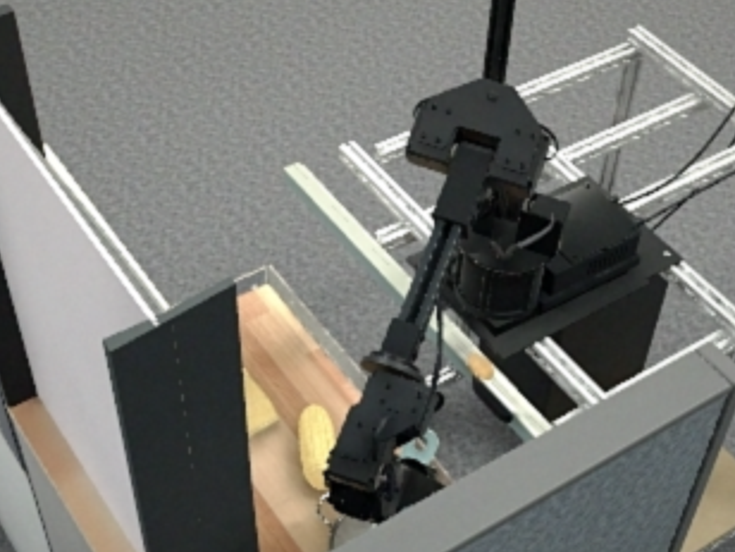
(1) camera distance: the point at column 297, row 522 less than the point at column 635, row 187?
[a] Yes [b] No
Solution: a
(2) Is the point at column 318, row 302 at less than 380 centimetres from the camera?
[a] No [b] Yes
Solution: b
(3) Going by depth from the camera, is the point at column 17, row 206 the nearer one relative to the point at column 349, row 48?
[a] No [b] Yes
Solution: b
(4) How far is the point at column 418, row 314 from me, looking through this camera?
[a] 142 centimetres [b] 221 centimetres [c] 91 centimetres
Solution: c
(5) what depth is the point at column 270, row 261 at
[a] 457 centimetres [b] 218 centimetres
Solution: b
